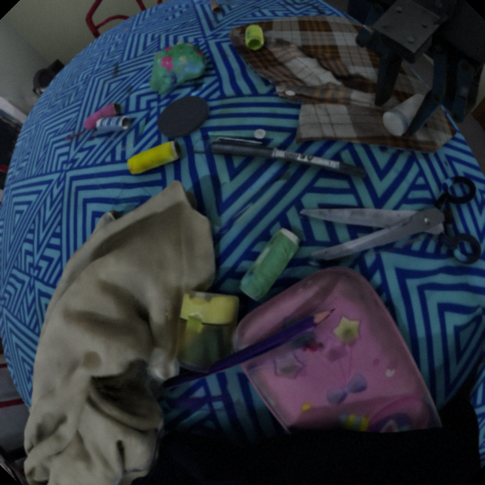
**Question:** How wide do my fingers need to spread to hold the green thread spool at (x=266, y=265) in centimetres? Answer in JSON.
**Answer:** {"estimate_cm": 2.0}

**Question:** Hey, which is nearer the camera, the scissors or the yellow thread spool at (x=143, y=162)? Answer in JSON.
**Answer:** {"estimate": "scissors"}

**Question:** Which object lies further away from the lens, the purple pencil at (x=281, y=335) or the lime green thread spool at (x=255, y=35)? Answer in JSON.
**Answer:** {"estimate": "lime green thread spool"}

